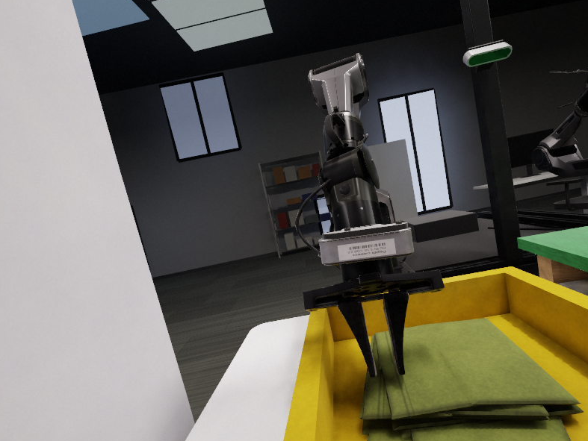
Input: Would you say the surface at x=144, y=333 is behind the surface at x=555, y=436, depth-wise, from the camera's view? Answer yes or no.
Output: Yes
Input: How do the surface at x=326, y=151 and the surface at x=56, y=235 compare, which is closer to the camera?
Output: surface at x=56, y=235
Input: How far back from the lens is the surface at x=508, y=258? [millimetres] Just the number.
Output: 671
Input: Calculate the distance from the surface at x=72, y=250 to the surface at x=326, y=151. [millimetres] Just the number.
Output: 290
Input: Give me the direct distance from the surface at x=508, y=258 to the surface at x=555, y=436. [millimetres] Just the number.
Output: 574
